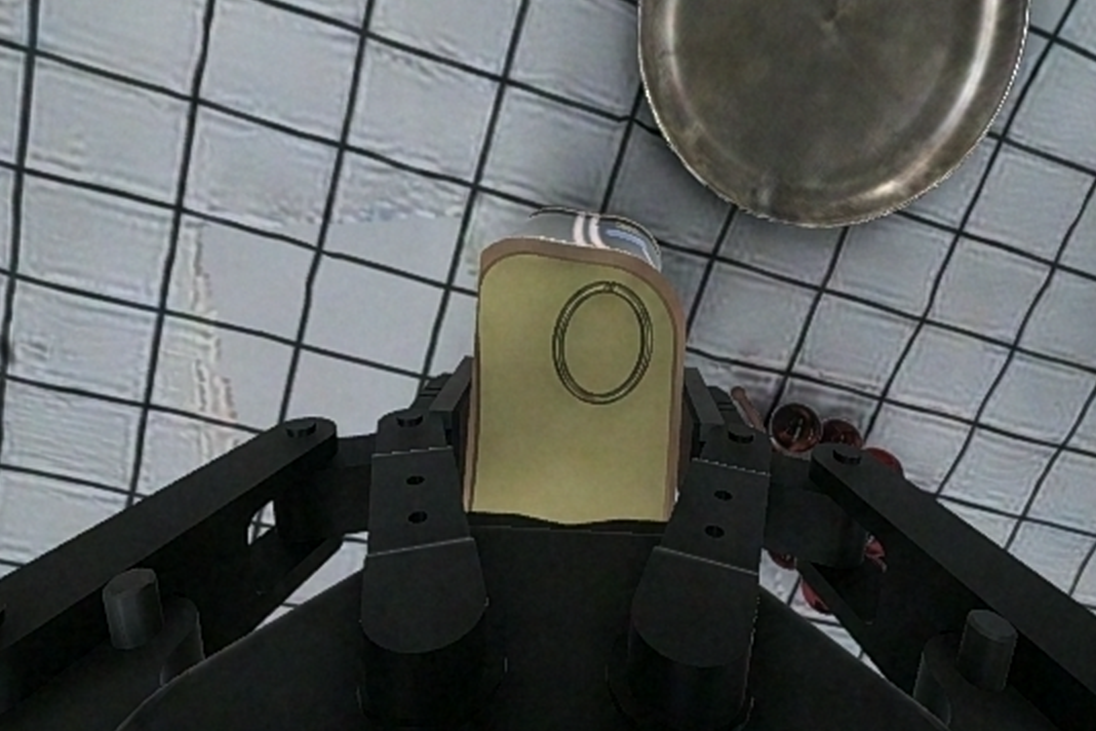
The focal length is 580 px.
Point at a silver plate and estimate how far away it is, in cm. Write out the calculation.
Location: (828, 21)
Endpoints: (636, 4), (1030, 4)
Apparent span = 1030 - 636 = 394 px
Real span ~ 13.9 cm
Distance from the camera = focal length * real span / apparent span = 580 * 13.9 / 394 = 20.5 cm
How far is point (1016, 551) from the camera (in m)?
0.279
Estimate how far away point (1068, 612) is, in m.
0.071
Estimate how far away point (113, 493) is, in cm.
22.3
